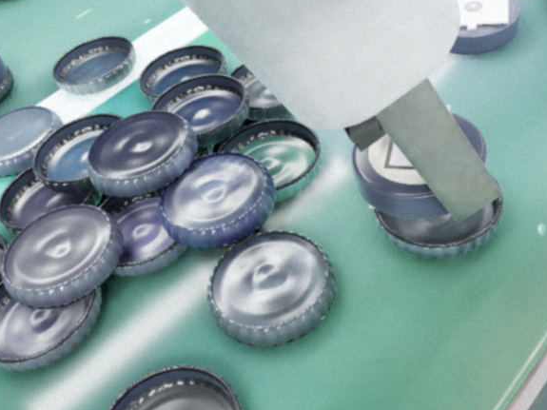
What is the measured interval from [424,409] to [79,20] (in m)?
0.41

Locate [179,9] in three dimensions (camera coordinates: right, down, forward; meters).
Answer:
(-0.071, -0.147, 0.484)

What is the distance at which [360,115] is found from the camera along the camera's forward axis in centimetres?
13.6

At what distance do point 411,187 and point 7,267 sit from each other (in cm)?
18.2

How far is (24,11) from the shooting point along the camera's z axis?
540 millimetres

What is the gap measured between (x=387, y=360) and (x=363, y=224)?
7.0 centimetres

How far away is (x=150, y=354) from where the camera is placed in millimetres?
269

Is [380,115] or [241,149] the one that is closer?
[380,115]

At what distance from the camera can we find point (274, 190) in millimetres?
300

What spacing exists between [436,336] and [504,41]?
0.634 feet

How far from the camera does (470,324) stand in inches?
9.67

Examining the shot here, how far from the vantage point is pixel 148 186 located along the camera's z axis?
0.30 m

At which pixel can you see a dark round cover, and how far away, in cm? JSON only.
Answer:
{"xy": [163, 143], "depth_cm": 31.3}

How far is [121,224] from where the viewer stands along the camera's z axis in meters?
0.33

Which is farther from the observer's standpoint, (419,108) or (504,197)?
(504,197)

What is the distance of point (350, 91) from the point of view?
130 millimetres

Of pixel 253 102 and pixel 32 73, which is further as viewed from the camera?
pixel 32 73

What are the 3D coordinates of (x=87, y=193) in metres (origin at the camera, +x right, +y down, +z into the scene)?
(-0.100, -0.006, 0.350)
